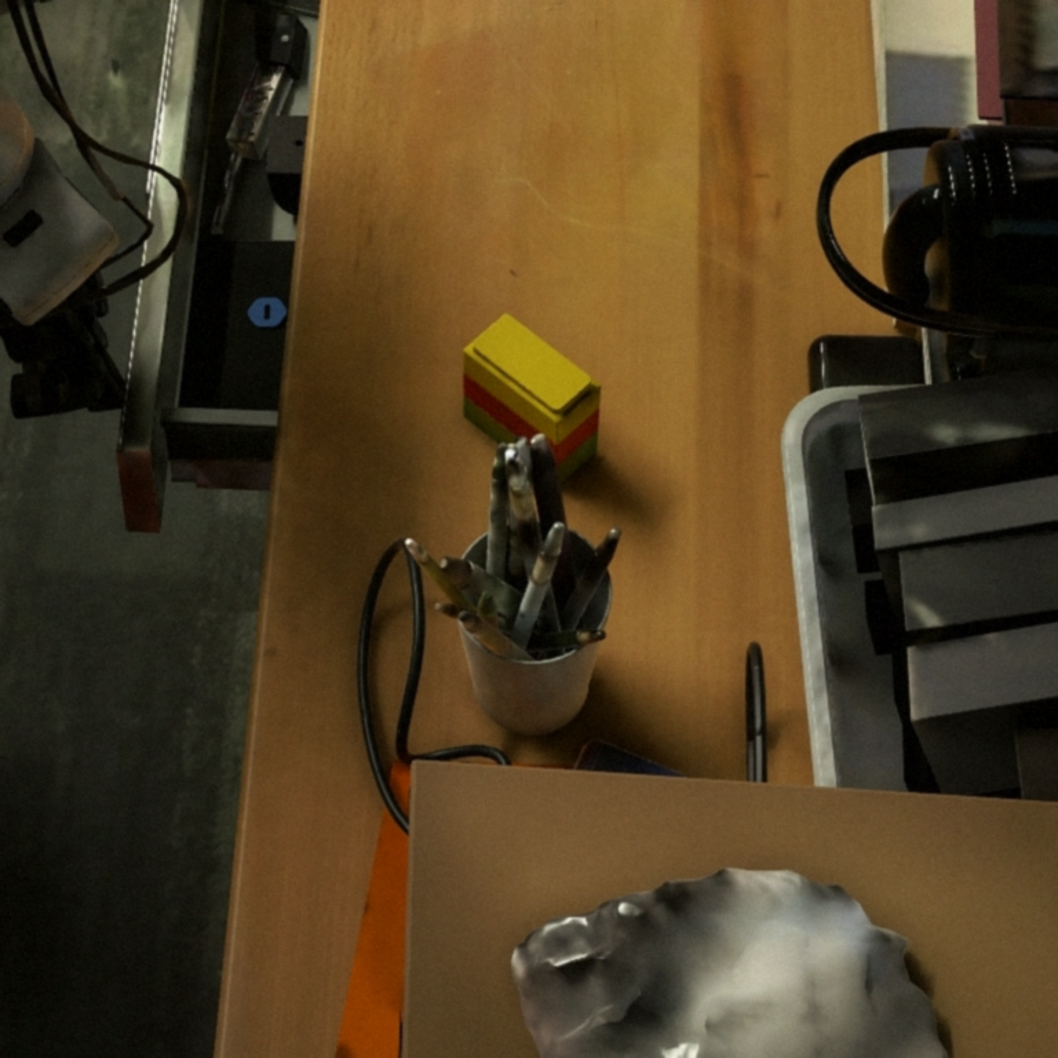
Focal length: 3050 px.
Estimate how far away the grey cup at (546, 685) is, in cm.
153.8
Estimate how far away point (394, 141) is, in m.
1.65
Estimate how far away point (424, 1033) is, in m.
1.04
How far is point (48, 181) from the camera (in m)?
1.48
